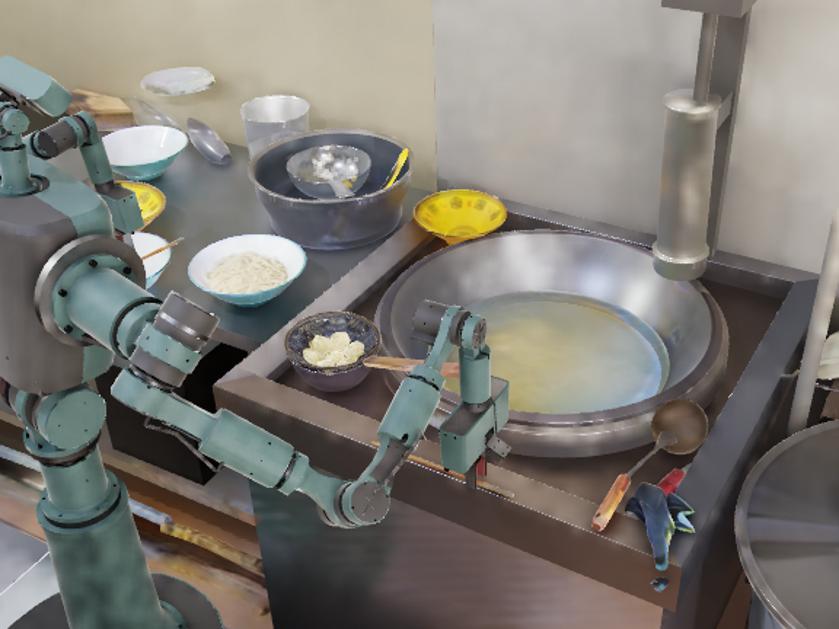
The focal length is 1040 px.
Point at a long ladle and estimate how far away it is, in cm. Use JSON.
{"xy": [669, 424], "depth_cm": 183.8}
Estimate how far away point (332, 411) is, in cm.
184.1
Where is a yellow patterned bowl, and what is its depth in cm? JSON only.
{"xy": [479, 211], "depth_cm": 244.7}
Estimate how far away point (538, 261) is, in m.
2.349
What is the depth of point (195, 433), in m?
1.379
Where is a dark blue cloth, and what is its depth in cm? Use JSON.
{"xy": [667, 516], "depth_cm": 158.8}
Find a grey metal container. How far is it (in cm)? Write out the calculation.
Location: (271, 114)
Edges: (245, 133), (307, 101)
Apparent size = sqrt((307 - 245)**2 + (133 - 101)**2) = 70 px
Real size ~ 17.7 cm
Distance from the camera = focal length * real size / apparent size = 1040 * 17.7 / 70 = 263.0 cm
